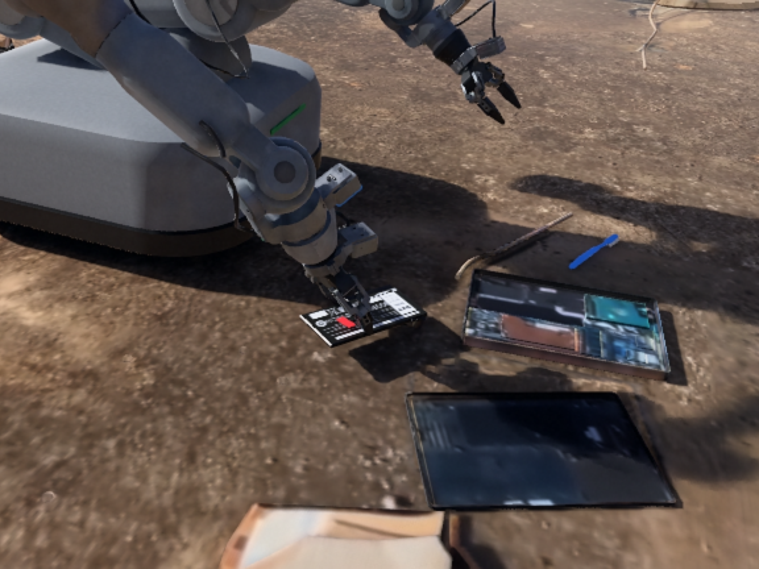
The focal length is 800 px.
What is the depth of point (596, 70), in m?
2.578
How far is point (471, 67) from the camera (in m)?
1.487
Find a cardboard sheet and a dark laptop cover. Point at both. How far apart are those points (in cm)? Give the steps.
Cardboard sheet: pixel (266, 527), depth ~ 90.9 cm
Dark laptop cover: pixel (550, 461), depth ~ 103.3 cm
Difference in the image plane ~ 35.6 cm
Depth difference = 103.3 - 90.9 = 12.4 cm
Distance = sqrt(difference in the image plane**2 + depth difference**2) = sqrt(35.6**2 + 12.4**2) = 37.7 cm
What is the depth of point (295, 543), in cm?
88.8
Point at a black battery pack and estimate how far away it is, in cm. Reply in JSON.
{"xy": [401, 311], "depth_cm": 122.0}
